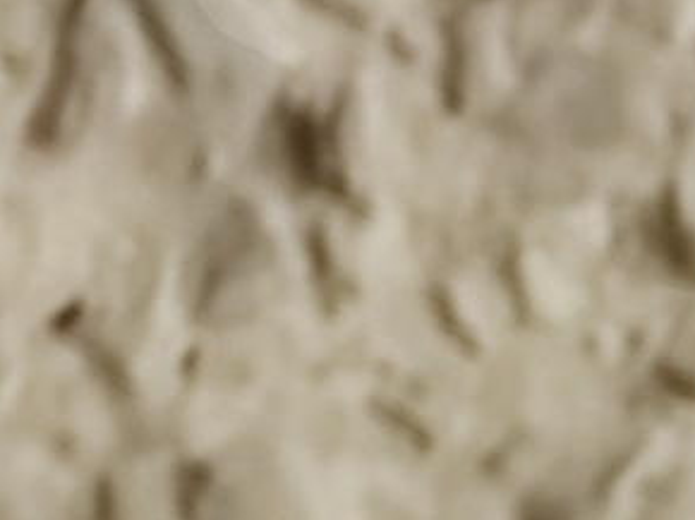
Operator: i need the depth for the spot at (56, 451)
Measure in centimetres. Leave out the unit.
Robot: 41.2
Operator: I want to know how far the spot at (355, 27) is from the camera. Measure in centimetres. Leave out the unit.
Robot: 43.8
Operator: How far into the scene is the spot at (621, 346), counting from the camera (centimetres)? Leave out the unit.
Robot: 40.0
Operator: depth from camera for the spot at (470, 267)
Measure in centimetres. Leave out the unit.
Robot: 41.2
Operator: Estimate how far the spot at (581, 291) lies from the spot at (621, 346) in the physical scene. Measure in centimetres. Leave out the unit.
Robot: 1.2
